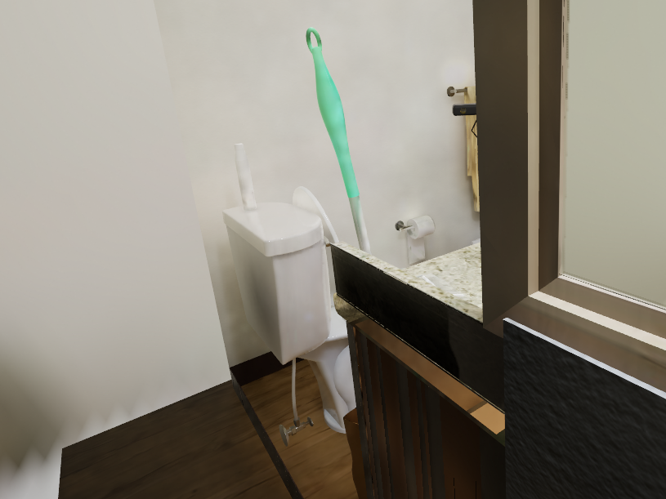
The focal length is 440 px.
> Give the 3D distance separating the white upright bar at (x=242, y=155) and the toilet paper at (x=429, y=227). [millimetres]
My estimate is 1010 millimetres.
> Distance, the toilet tank lid at (x=306, y=228) to the surface at (x=274, y=266)? [millimetres]
Roughly 127 millimetres in a straight line.
> What's the difference between how far the toilet paper at (x=429, y=227) is and how far the toilet tank lid at (x=306, y=228) is from the camera? [millimetres]
877 millimetres behind.
> What is the distance between the camera and the white upright bar at (x=242, y=155)? [millimetres]
Somewhere near 1377 millimetres.
